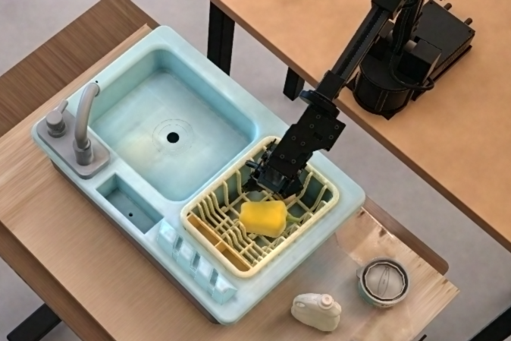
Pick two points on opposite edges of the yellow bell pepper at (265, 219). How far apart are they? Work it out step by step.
True size ≈ 8.0 cm
Edges: (238, 219), (299, 219)
Apparent size = 299 − 238 = 61 px
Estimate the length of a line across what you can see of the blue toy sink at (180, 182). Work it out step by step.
True size ≈ 26.7 cm
Edges: (125, 238), (260, 102)
Apparent size = √((260 − 125)² + (238 − 102)²) = 192 px
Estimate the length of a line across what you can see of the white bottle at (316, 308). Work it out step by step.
True size ≈ 6.2 cm
Edges: (294, 299), (339, 318)
Apparent size = √((339 − 294)² + (318 − 299)²) = 49 px
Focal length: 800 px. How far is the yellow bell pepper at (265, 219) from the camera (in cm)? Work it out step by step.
Depth = focal length × true size ÷ apparent size = 800 × 8.0 ÷ 61 = 104.9 cm
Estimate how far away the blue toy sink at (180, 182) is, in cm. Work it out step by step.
Depth = focal length × true size ÷ apparent size = 800 × 26.7 ÷ 192 = 111.2 cm
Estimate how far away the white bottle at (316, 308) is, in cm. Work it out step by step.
Depth = focal length × true size ÷ apparent size = 800 × 6.2 ÷ 49 = 101.2 cm
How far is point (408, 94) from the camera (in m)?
1.180
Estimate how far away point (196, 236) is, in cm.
103.4
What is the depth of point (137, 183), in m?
1.074
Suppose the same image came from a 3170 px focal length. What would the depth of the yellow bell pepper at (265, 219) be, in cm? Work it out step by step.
Depth = focal length × true size ÷ apparent size = 3170 × 8.0 ÷ 61 = 415.7 cm
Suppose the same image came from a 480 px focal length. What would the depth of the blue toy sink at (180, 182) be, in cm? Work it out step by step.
Depth = focal length × true size ÷ apparent size = 480 × 26.7 ÷ 192 = 66.8 cm
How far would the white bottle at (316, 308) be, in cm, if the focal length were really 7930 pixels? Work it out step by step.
Depth = focal length × true size ÷ apparent size = 7930 × 6.2 ÷ 49 = 1003.4 cm
